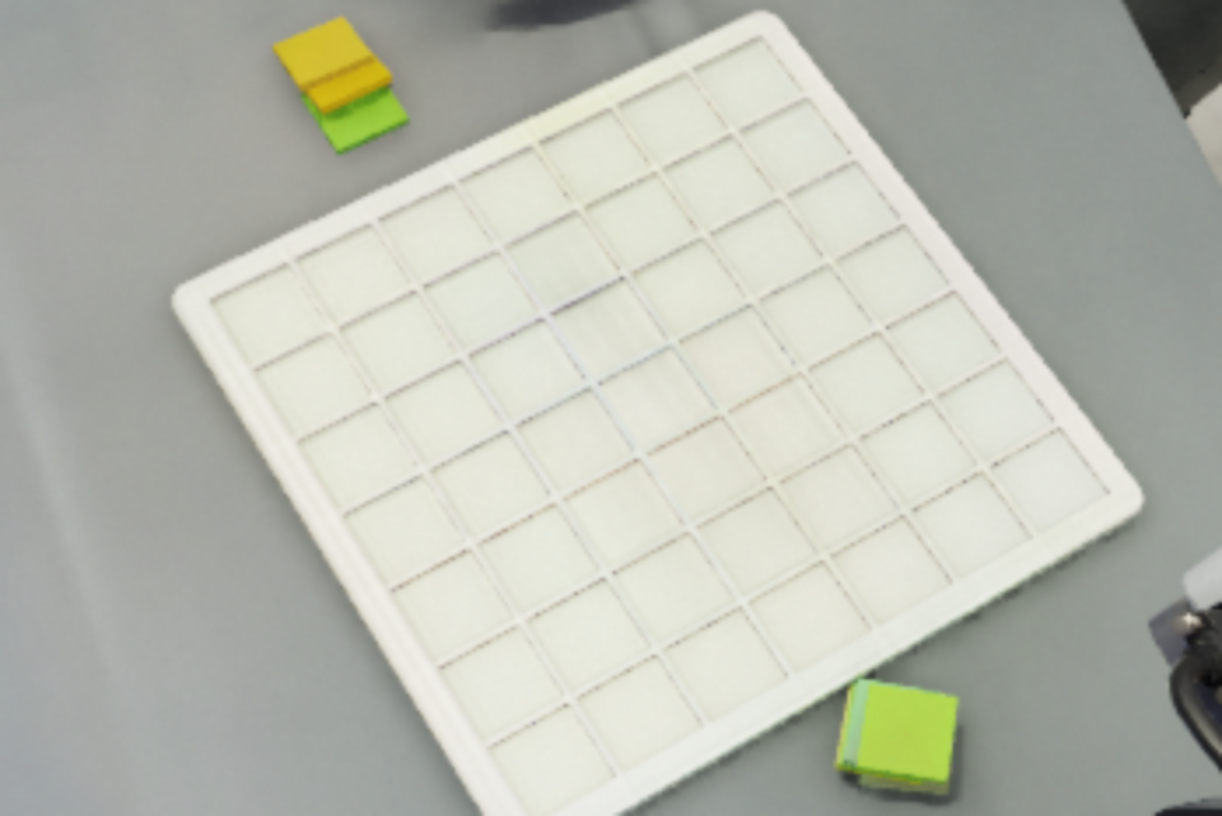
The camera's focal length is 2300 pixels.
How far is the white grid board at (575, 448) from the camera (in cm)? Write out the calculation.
Physical size ≈ 22.8 cm
Edge pixels: (342, 584), (944, 234)
Size in pixels = √((944 - 342)² + (584 - 234)²) = 696 px
Depth = focal length × physical size / size in pixels = 2300 × 22.8 / 696 = 75.3 cm
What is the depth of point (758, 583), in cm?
70.9
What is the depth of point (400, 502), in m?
0.712
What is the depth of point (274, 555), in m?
0.706
